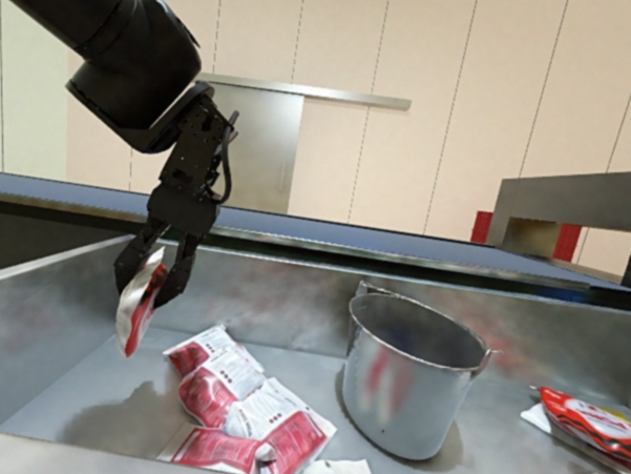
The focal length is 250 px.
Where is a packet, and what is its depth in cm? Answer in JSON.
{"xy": [133, 316], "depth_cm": 27.9}
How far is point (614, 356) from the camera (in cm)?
58.4
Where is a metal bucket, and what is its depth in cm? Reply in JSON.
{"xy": [408, 384], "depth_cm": 37.0}
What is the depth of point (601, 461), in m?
0.437
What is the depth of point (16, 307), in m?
0.353
